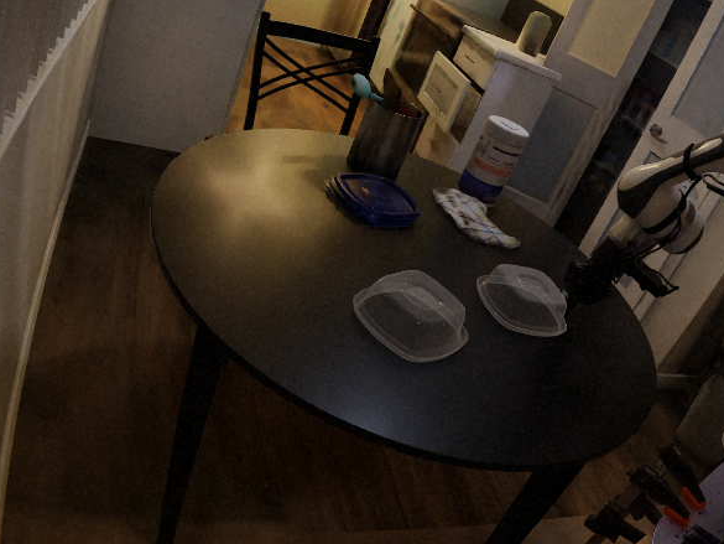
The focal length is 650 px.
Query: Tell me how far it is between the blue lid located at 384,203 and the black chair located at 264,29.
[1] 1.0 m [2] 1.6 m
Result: 1
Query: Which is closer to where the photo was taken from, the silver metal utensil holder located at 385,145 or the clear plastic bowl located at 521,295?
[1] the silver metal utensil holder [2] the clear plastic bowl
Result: 2
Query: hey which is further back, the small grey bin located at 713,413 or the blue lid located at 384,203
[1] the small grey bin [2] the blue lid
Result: 1
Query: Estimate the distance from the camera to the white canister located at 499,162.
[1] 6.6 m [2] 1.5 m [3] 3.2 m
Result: 2
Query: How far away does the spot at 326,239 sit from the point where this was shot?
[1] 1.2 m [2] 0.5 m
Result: 1
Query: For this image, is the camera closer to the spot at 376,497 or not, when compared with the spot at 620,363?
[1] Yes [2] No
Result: 2
